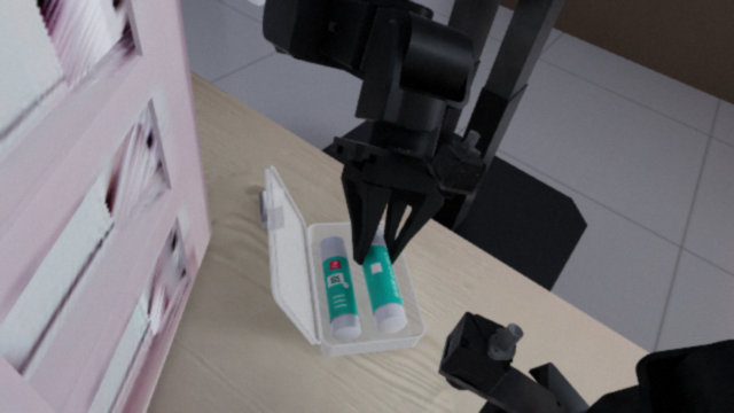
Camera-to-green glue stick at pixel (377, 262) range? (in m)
0.386m
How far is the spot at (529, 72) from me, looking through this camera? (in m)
0.758m
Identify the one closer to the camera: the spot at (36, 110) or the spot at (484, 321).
The spot at (36, 110)
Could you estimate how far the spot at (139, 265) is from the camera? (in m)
0.269m
